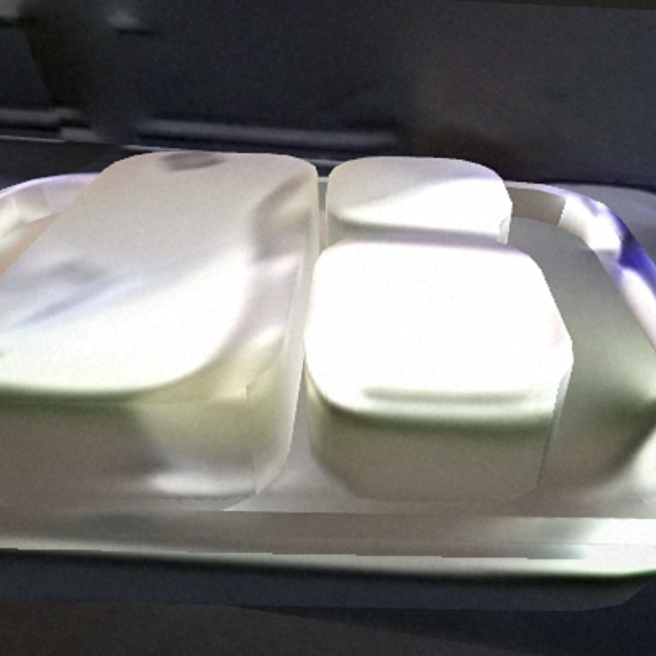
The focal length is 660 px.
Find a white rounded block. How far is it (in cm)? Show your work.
Pixel: (415, 360)
Edge pixels: (304, 369), (571, 369)
Apparent span = 571 - 304 = 267 px
Real span ~ 5.6 cm
Distance from the camera = focal length * real span / apparent span = 660 * 5.6 / 267 = 13.8 cm
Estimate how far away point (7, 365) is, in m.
0.14
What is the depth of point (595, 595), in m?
0.15
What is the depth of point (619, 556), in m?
0.13
